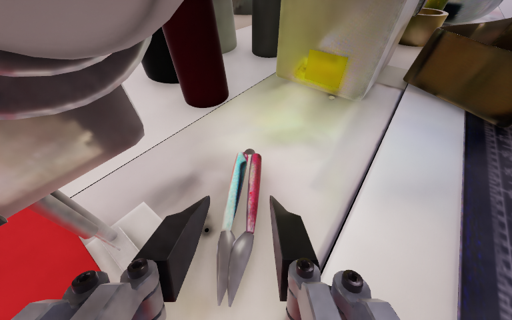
(1) lateral/vertical alignment correction for point (495, 78)
Use centimeters. Reply in plain English.
Solution: Adjust 23.9 centimetres to the right and 8.2 centimetres up.
(2) Break down the path from the hand to point (469, 71) into its three gripper-frame parts. Use centimeters. Reply in plain English.
Solution: That's 23.1 centimetres to the right, 9.0 centimetres up and 10.1 centimetres forward.
(3) left or right of the gripper, point (471, 35)? Reply in plain English.
Solution: Should be right.
